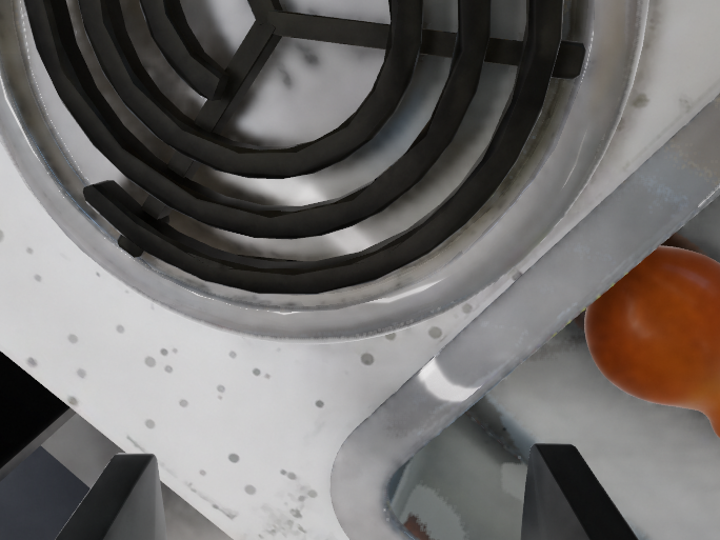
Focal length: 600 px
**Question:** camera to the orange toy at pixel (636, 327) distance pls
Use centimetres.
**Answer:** 16.5 centimetres

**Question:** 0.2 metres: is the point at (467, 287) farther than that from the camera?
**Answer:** no

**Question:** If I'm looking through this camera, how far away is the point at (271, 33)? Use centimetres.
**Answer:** 11.1 centimetres

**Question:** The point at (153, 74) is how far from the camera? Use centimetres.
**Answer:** 12.3 centimetres

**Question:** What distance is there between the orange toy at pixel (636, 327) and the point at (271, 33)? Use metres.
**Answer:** 0.122 metres

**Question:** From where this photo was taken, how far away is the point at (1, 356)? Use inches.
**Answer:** 15.0 inches

